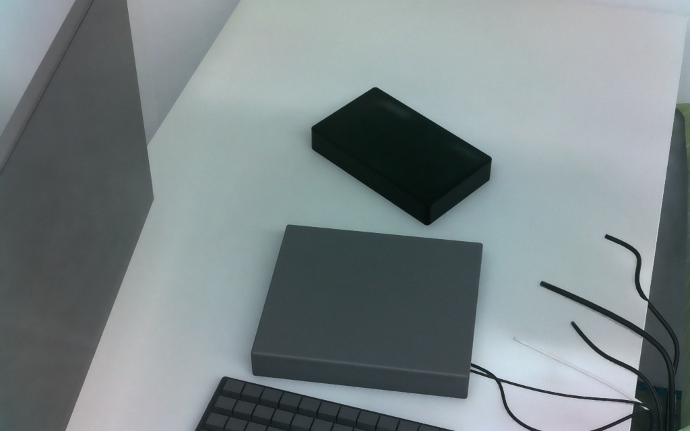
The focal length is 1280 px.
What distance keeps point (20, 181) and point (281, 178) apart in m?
0.614

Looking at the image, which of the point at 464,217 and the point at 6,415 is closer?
the point at 6,415

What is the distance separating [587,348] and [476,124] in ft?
1.241

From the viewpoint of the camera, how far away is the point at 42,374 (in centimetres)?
95.7

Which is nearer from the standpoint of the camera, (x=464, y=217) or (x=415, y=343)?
(x=415, y=343)

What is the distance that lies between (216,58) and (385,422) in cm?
65.6

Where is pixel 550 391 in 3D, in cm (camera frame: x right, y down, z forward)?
(19.7, 16.9, 122.3)

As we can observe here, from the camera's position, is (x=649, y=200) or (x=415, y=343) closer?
(x=415, y=343)

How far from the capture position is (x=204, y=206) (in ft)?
4.715

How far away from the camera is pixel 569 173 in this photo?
1.477 meters

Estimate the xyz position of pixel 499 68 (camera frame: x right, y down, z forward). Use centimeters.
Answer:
(19.9, -18.9, 163.8)

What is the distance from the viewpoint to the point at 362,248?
133.2 centimetres

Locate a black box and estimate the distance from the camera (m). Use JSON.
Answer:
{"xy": [370, 141], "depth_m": 1.472}

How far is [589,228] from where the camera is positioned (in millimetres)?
1404

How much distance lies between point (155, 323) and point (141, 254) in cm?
10.7

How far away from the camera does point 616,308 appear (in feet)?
4.300

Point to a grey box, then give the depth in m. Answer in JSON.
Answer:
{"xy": [341, 325], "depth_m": 1.248}

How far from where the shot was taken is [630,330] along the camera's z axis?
128.8 cm

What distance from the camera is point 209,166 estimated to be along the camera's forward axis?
149.2 centimetres
